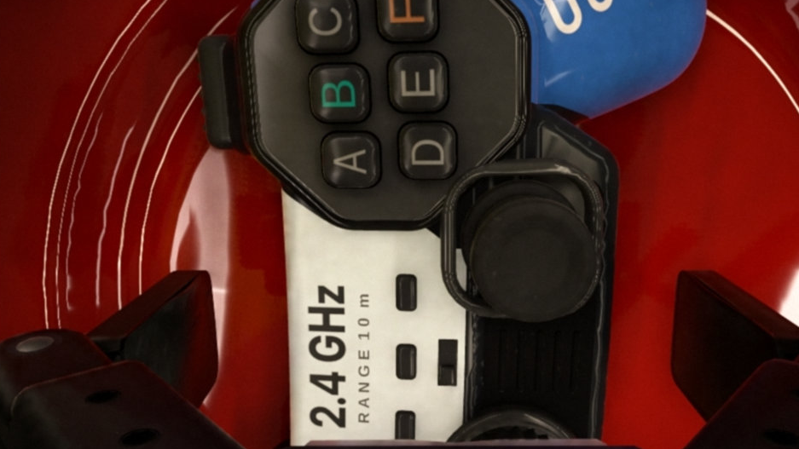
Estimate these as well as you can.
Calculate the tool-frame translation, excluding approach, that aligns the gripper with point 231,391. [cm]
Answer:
left 4.9 centimeters / down 2.7 centimeters
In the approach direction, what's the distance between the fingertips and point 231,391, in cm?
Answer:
1.3 centimeters
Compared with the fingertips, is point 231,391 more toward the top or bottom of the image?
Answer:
bottom
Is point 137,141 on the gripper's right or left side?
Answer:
left
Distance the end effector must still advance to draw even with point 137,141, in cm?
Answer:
1.1 centimeters
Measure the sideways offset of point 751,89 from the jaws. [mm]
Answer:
right 67 millimeters
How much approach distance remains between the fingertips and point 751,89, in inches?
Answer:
0.6 inches
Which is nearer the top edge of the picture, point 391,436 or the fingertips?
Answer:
the fingertips
